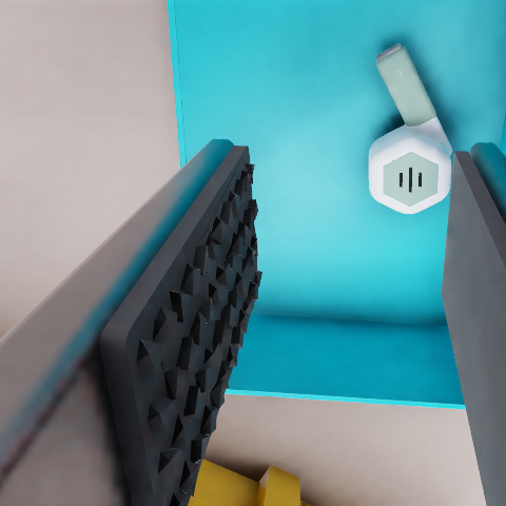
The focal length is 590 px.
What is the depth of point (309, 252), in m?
0.14
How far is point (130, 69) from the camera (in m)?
0.12
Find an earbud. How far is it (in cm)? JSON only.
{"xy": [415, 179], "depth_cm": 11.8}
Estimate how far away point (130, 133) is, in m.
0.13
